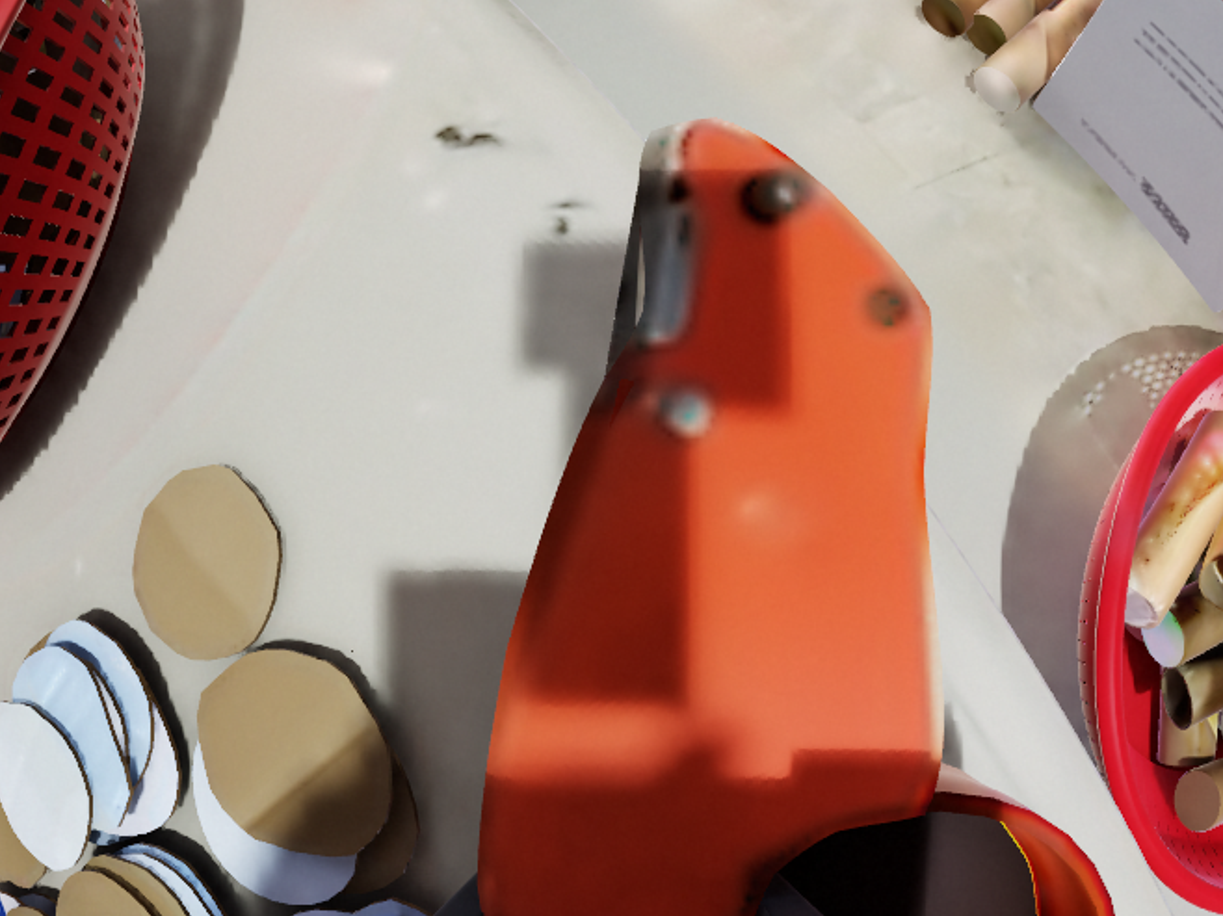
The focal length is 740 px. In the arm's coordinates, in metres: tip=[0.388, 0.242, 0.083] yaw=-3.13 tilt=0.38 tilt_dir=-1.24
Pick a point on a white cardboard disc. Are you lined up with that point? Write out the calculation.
White cardboard disc: pixel (36, 760)
Spot straight below the gripper: (653, 793)
Gap right in the picture: about -0.175 m
Gap up in the picture: about -0.013 m, after correcting for the viewing angle (in raw pixels, the point is above the landing spot)
Picture right, in the arm's axes = (cos(yaw), sin(yaw)) = (cos(-3.13), sin(-3.13)) = (-1.000, -0.012)
Picture up, in the arm's axes = (-sin(yaw), cos(yaw)) = (0.012, -1.000)
Move = gap right * picture right + gap up * picture up = -0.175 * (-1.000, -0.012) + (-0.013) * (0.012, -1.000) = (0.175, 0.015) m
Goal = tip + move = (0.388, 0.242) + (0.175, 0.015) = (0.563, 0.257) m
Distance to move = sqrt(0.175^2 + 0.015^2) = 0.176 m
Lined up (within 0.02 m)? 0.176 >= 0.02, so no
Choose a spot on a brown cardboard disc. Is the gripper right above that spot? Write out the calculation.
Brown cardboard disc: pixel (268, 731)
Spot straight below the gripper: (653, 793)
Gap right in the picture: about -0.093 m
Gap up in the picture: about 0.007 m
Picture right, in the arm's axes = (cos(yaw), sin(yaw)) = (cos(-3.13), sin(-3.13)) = (-1.000, -0.012)
Picture up, in the arm's axes = (-sin(yaw), cos(yaw)) = (0.012, -1.000)
Move = gap right * picture right + gap up * picture up = -0.093 * (-1.000, -0.012) + 0.007 * (0.012, -1.000) = (0.093, -0.006) m
Goal = tip + move = (0.388, 0.242) + (0.093, -0.006) = (0.481, 0.236) m
Distance to move = sqrt(0.093^2 + (-0.006)^2) = 0.093 m
Lined up (within 0.02 m)? 0.093 >= 0.02, so no
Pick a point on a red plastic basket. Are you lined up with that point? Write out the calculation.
Red plastic basket: pixel (34, 335)
Spot straight below the gripper: (653, 793)
Gap right in the picture: about -0.165 m
Gap up in the picture: about 0.105 m
Picture right, in the arm's axes = (cos(yaw), sin(yaw)) = (cos(-3.13), sin(-3.13)) = (-1.000, -0.012)
Picture up, in the arm's axes = (-sin(yaw), cos(yaw)) = (0.012, -1.000)
Move = gap right * picture right + gap up * picture up = -0.165 * (-1.000, -0.012) + 0.105 * (0.012, -1.000) = (0.166, -0.103) m
Goal = tip + move = (0.388, 0.242) + (0.166, -0.103) = (0.554, 0.139) m
Distance to move = sqrt(0.166^2 + (-0.103)^2) = 0.195 m
Lined up (within 0.02 m)? 0.195 >= 0.02, so no
